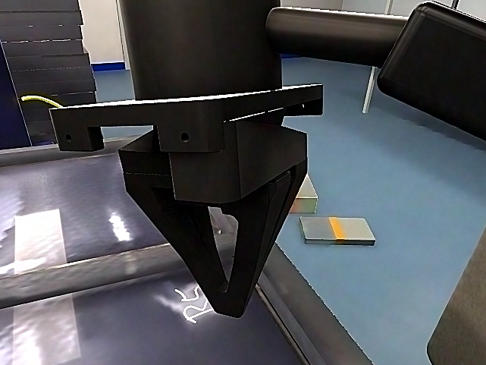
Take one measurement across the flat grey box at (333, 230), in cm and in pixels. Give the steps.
Real size ≈ 40.8 cm
Edges: (301, 230), (371, 231)
Apparent size = √((371 - 301)² + (231 - 230)²) = 70 px
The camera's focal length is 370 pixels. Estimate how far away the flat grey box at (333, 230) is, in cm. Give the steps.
Depth = focal length × real size / apparent size = 370 × 40.8 / 70 = 215.7 cm
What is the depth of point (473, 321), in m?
0.347
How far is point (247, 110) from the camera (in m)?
0.107
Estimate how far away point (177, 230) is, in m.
0.163
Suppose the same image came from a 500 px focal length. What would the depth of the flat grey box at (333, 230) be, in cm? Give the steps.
Depth = focal length × real size / apparent size = 500 × 40.8 / 70 = 291.4 cm
